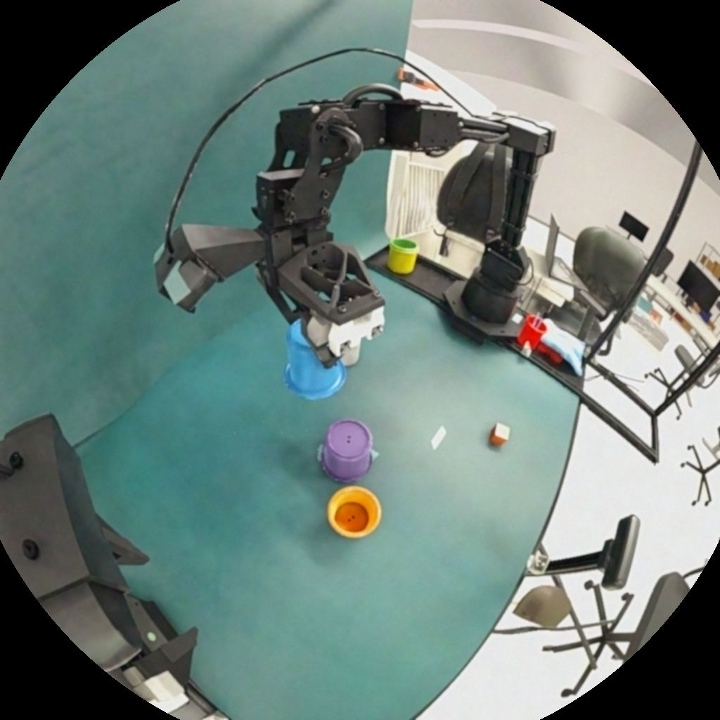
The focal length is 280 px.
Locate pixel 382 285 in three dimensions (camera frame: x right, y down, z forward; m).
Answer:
(0.057, -0.187, 0.675)

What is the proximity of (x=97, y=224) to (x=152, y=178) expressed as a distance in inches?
4.34

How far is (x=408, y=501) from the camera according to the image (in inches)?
13.75

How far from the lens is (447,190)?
103.3cm

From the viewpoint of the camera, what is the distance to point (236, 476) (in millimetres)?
347

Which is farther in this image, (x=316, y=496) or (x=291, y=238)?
(x=316, y=496)

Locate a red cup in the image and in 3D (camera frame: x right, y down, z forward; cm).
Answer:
[531,332], at (39.2, -6.2, 54.8)

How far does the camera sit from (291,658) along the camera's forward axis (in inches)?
7.39

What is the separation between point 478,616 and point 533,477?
245mm

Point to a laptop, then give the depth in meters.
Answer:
[567, 275], 0.941 meters

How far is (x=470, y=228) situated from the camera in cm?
107.0

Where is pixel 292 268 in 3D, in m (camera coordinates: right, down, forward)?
(-0.048, -0.064, 0.185)

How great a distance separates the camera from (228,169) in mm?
366

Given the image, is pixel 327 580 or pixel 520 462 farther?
pixel 520 462

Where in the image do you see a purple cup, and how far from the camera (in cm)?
(349, 462), 31.7 cm

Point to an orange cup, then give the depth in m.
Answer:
[370,509], 0.309 m

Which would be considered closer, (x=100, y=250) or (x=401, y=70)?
(x=100, y=250)

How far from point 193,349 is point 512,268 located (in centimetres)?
67.0

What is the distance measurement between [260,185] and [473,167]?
44.17 inches

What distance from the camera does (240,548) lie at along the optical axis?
0.281 metres

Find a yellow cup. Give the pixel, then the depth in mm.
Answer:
[404,262], 706 mm

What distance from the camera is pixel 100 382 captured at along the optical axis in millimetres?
337
